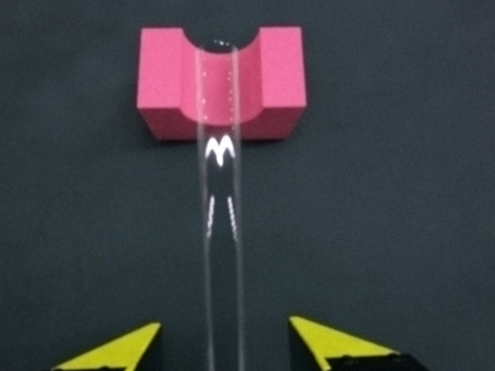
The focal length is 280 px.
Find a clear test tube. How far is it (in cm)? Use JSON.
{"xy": [223, 367], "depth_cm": 12.0}
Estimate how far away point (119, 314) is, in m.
0.147
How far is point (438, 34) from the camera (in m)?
0.181
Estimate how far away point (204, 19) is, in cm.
18.4
